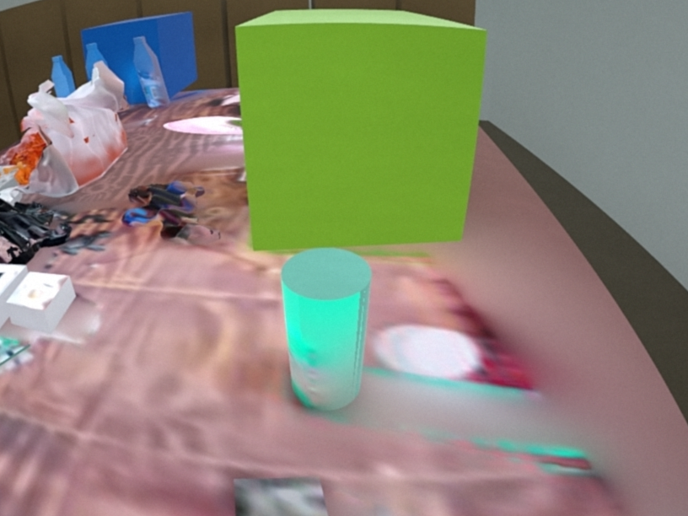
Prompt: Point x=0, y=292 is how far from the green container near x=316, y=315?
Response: Approx. 0.357 metres

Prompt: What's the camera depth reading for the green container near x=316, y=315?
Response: Approx. 0.268 metres

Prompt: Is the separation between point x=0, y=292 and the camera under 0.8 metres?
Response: Yes

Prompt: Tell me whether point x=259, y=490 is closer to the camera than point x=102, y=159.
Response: Yes

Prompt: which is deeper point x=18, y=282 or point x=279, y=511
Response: Point x=18, y=282

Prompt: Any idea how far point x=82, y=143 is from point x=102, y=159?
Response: Approx. 0.056 metres

